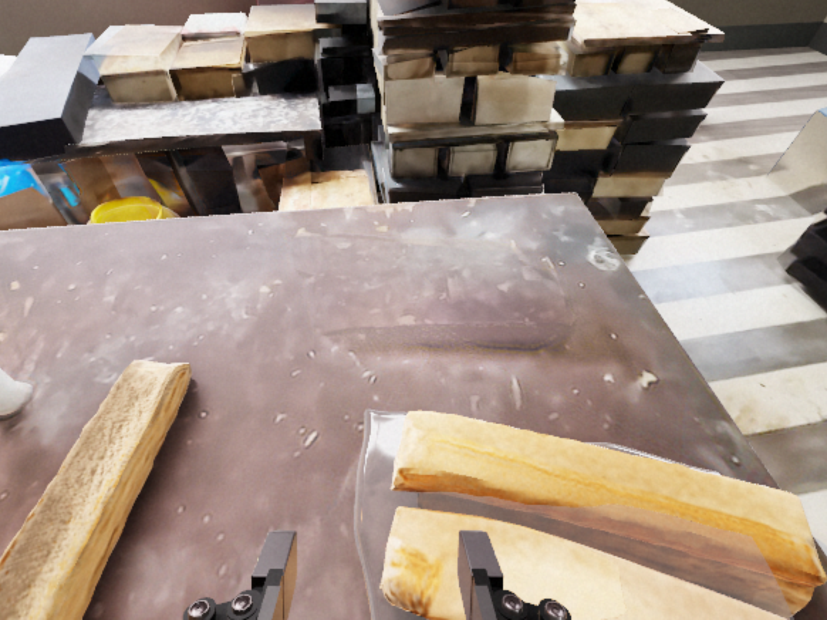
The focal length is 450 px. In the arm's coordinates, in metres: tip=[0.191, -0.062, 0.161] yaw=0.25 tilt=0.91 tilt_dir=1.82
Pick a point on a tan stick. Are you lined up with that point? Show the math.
Tan stick: pixel (23, 585)
Going straight down, the gripper lands at: (379, 600)
Offset right in the picture: about -0.159 m
Offset up in the picture: about 0.007 m
Picture right, in the arm's axes = (cos(yaw), sin(yaw)) = (cos(0.25), sin(0.25)) = (0.969, 0.247)
Picture up, in the arm's axes = (-sin(yaw), cos(yaw)) = (-0.247, 0.969)
Move = offset right * picture right + offset up * picture up = -0.159 * (0.969, 0.247) + 0.007 * (-0.247, 0.969) = (-0.156, -0.032) m
Goal = tip + move = (0.191, -0.062) + (-0.156, -0.032) = (0.035, -0.094) m
Length of the move = sqrt((-0.156)^2 + (-0.032)^2) = 0.159 m
Lined up (within 0.02 m)? 0.159 >= 0.02, so no
